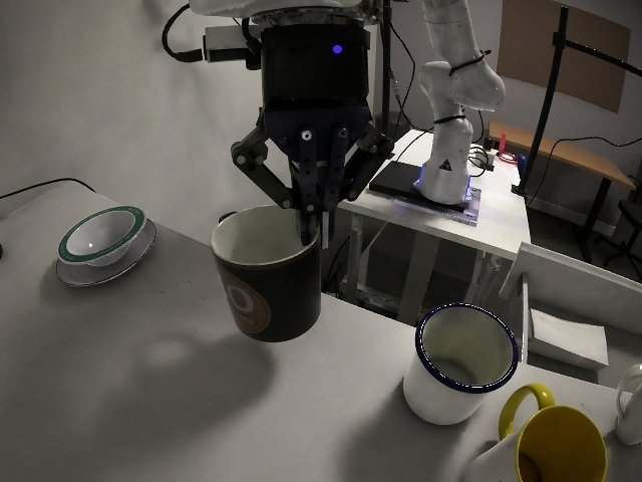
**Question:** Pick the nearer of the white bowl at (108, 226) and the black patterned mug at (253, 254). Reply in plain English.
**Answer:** Of the two, the white bowl at (108, 226) and the black patterned mug at (253, 254), the one nearest the camera is the black patterned mug.

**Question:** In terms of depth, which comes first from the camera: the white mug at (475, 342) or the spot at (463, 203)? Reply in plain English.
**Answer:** Looking at the white mug at (475, 342) and the spot at (463, 203), the camera sits closer to the white mug at (475, 342).

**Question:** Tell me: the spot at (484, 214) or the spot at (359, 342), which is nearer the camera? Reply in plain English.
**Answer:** Between the spot at (484, 214) and the spot at (359, 342), the lens is nearest to the spot at (359, 342).

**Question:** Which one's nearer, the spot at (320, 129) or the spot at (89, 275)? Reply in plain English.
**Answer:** Between the spot at (320, 129) and the spot at (89, 275), the one that comes first in depth is the spot at (320, 129).

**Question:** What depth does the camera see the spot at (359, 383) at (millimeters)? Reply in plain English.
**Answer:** The spot at (359, 383) appears at a camera distance of 280 mm.

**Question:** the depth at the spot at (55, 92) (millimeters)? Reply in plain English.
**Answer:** The distance from the camera to the spot at (55, 92) is 596 mm.

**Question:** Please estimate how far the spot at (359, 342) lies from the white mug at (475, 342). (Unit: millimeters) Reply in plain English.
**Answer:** The segment joining the spot at (359, 342) and the white mug at (475, 342) has a length of 124 mm.

